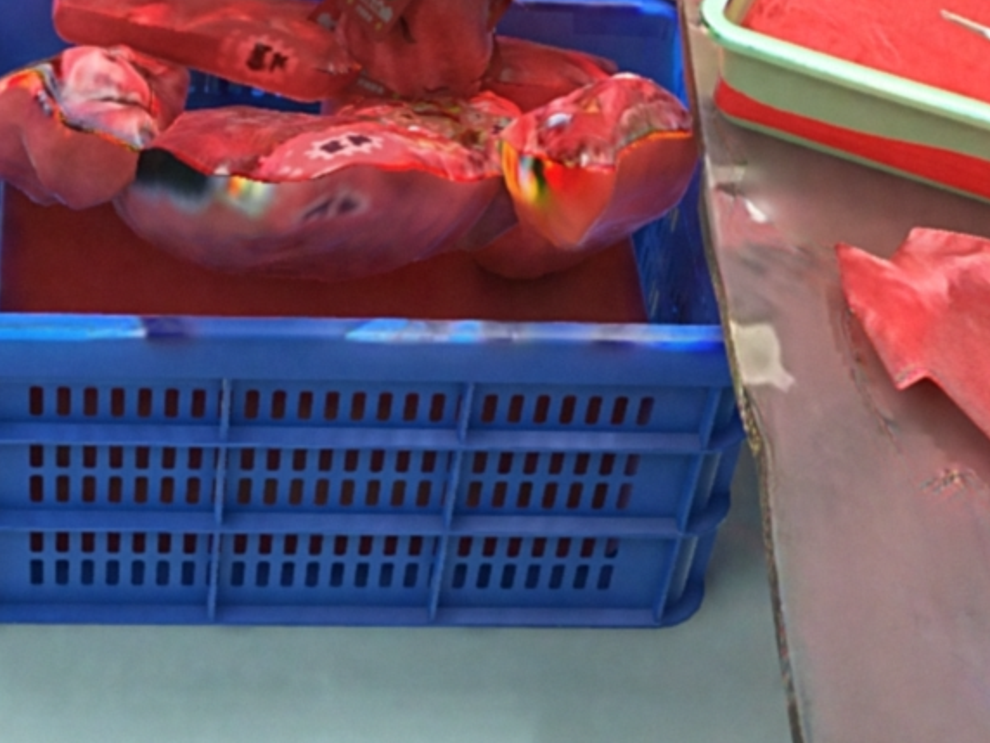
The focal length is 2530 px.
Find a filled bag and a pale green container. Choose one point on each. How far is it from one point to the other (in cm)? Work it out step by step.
Filled bag: at (369, 172), depth ≈ 178.2 cm
Pale green container: at (764, 66), depth ≈ 180.8 cm
Difference across the image ≈ 29.2 cm
Depth difference = 180.8 − 178.2 = 2.6 cm
Straight-line distance = √(difference across the image² + depth difference²) = √(29.2² + 2.6²) = 29.3 cm
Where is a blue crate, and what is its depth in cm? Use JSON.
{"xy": [670, 549], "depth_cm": 199.5}
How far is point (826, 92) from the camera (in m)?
1.803
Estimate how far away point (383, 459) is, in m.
1.956
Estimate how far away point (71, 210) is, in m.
2.011
